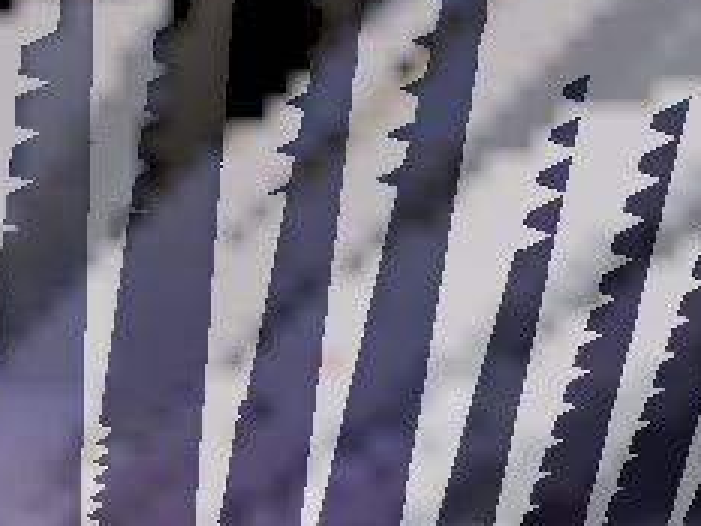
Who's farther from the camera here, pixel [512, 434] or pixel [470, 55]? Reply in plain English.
As for pixel [512, 434] and pixel [470, 55], the farther away is pixel [512, 434].

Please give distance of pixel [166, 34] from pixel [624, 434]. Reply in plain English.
Measured point to point, pixel [166, 34] and pixel [624, 434] are 2.8 ft apart.

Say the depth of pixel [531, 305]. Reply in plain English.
The depth of pixel [531, 305] is 6.8 ft.

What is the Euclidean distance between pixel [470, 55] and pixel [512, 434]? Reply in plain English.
As the crow flies, pixel [470, 55] to pixel [512, 434] is 1.8 ft.

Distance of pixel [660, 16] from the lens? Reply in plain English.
Pixel [660, 16] is at a depth of 6.2 ft.

